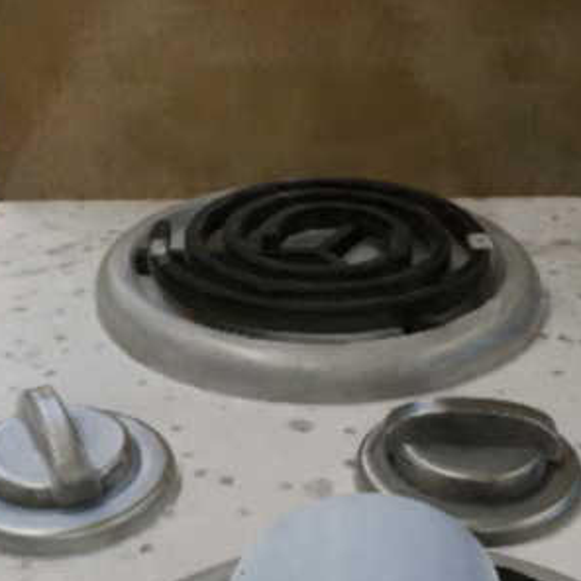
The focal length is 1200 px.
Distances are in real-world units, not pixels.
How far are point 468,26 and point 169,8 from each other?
0.10 metres

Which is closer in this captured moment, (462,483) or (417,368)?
(462,483)

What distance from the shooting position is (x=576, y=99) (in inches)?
16.78

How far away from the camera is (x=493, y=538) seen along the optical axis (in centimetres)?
25.5

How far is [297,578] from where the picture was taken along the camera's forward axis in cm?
14.3

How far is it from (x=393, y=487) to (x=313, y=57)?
0.644 feet

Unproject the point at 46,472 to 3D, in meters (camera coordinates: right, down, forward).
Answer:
(-0.053, 0.040, 0.262)

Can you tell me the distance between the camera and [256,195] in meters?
0.40

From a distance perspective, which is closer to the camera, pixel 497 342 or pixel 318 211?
pixel 497 342

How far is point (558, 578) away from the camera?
0.747ft

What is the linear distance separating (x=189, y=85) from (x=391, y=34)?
0.235 feet

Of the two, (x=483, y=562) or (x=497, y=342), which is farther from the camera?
(x=497, y=342)

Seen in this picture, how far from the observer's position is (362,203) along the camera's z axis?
1.282 feet

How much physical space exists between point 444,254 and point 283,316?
2.30 inches

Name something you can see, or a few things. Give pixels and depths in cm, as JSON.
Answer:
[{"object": "stove knob", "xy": [50, 444], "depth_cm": 25.9}]

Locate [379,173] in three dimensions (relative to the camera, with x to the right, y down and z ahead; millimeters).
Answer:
(32, -42, 436)

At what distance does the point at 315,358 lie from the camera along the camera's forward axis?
0.31 m

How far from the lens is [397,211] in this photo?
1.258 ft
